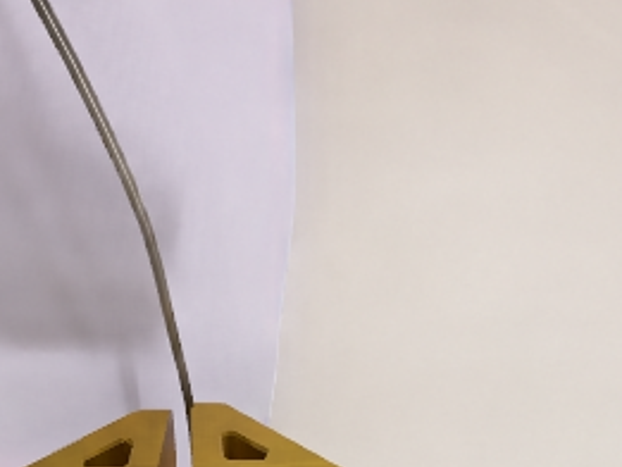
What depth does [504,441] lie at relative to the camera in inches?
6.56

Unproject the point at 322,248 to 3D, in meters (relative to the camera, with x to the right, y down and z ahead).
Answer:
(0.001, 0.002, 0.125)

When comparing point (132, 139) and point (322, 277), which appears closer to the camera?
point (132, 139)

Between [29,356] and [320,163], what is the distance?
5.7 centimetres

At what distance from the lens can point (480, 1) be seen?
0.311 ft

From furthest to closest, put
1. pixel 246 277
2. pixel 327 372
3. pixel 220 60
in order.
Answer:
pixel 327 372 > pixel 246 277 > pixel 220 60

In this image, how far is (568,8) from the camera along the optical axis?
96 mm

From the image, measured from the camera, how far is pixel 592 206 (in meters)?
0.12

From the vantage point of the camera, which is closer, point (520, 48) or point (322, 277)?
point (520, 48)

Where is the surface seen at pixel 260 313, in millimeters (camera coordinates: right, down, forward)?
(-7, 11, 132)

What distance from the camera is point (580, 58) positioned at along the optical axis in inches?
3.96

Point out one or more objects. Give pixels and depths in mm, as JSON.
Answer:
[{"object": "grey wires", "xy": [72, 65], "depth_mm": 74}]

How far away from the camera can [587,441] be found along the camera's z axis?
0.17 m

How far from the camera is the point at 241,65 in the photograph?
0.10 meters

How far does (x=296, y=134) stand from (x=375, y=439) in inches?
2.93

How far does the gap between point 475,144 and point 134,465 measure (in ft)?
0.17

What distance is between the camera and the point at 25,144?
0.348 feet
